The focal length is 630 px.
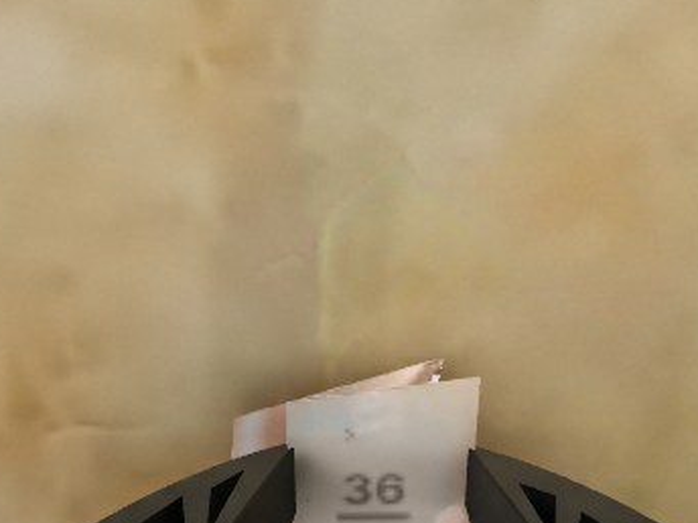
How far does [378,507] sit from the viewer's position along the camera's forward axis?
11.0 cm

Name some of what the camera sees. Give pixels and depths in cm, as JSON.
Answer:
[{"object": "folded paper tag", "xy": [347, 477], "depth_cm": 10.9}]

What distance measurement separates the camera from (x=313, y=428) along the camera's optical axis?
107mm

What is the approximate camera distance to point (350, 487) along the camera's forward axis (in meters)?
0.109

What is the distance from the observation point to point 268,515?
93mm

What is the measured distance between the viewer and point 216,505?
91 millimetres

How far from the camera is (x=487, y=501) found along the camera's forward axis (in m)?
0.094

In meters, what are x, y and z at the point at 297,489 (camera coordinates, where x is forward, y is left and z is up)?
(0.109, 0.009, -0.041)

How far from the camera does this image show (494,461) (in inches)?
4.02

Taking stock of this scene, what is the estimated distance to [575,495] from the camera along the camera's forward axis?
87mm

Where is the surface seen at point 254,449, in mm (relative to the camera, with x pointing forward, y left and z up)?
(131, 20, -40)
